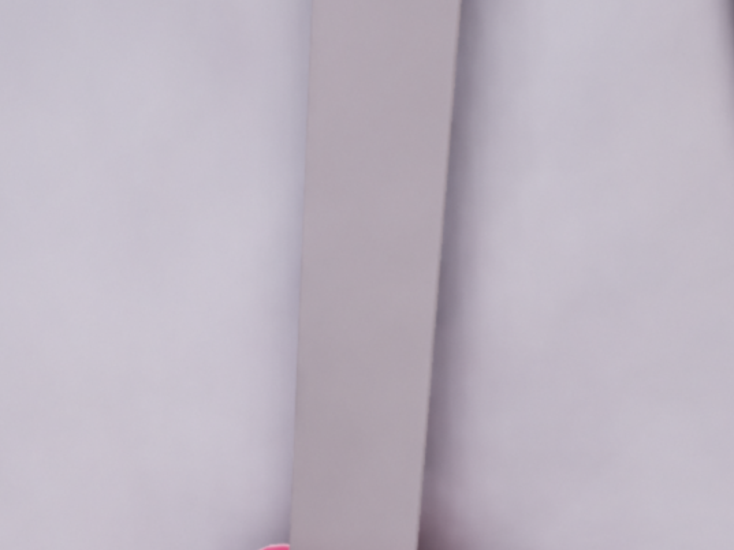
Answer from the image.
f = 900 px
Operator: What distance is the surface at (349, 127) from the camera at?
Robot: About 8.5 cm
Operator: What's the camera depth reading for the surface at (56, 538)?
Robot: About 13.5 cm
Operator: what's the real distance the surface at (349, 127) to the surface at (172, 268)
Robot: About 4.4 cm
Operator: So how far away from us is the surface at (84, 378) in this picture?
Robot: About 12.6 cm
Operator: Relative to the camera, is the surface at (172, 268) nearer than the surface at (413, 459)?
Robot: No
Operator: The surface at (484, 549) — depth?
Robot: About 13.1 cm
